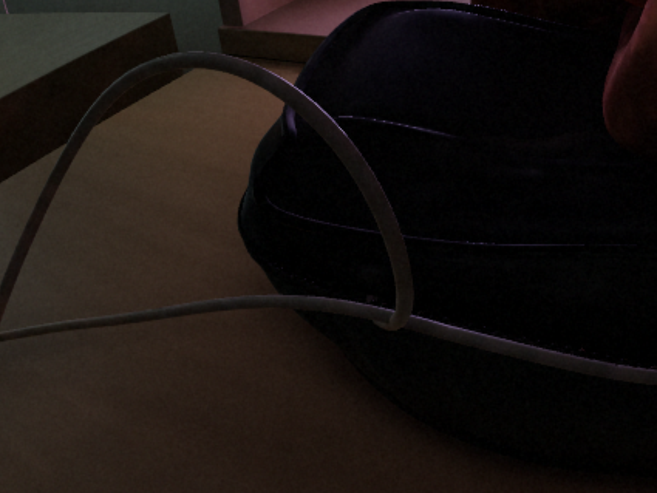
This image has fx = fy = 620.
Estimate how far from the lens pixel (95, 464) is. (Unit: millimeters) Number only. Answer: 148
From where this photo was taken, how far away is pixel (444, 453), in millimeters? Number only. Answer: 145
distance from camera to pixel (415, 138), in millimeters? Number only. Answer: 164
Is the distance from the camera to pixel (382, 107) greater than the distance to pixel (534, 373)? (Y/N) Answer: Y.
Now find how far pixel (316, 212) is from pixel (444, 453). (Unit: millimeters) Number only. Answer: 68
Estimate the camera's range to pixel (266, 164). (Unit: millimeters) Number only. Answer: 159
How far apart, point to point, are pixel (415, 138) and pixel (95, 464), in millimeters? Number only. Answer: 121
